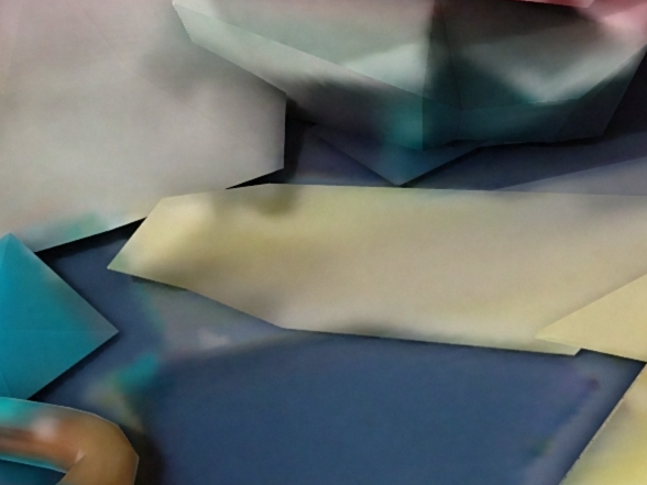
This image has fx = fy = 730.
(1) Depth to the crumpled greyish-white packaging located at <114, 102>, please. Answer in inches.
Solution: About 5.7 inches.
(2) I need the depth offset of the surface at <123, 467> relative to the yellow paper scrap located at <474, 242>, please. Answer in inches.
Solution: About -1.1 inches.
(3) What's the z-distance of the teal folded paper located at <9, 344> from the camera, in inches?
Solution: About 4.7 inches.
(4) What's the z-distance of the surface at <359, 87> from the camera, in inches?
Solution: About 5.4 inches.
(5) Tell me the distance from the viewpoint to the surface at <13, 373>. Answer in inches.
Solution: About 4.6 inches.
